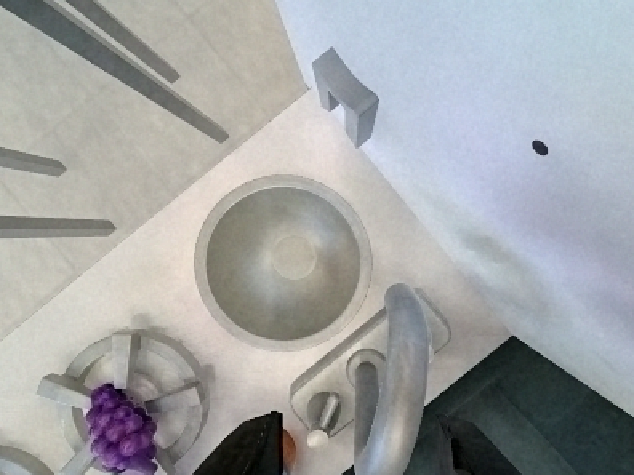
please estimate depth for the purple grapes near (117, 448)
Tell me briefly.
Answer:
Somewhere near 25.7 centimetres.
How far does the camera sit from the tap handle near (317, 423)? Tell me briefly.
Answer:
The camera is 23.9 centimetres from the tap handle near (317, 423).
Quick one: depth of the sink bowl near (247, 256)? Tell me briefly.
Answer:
It's roughly 34.6 centimetres from the lens.
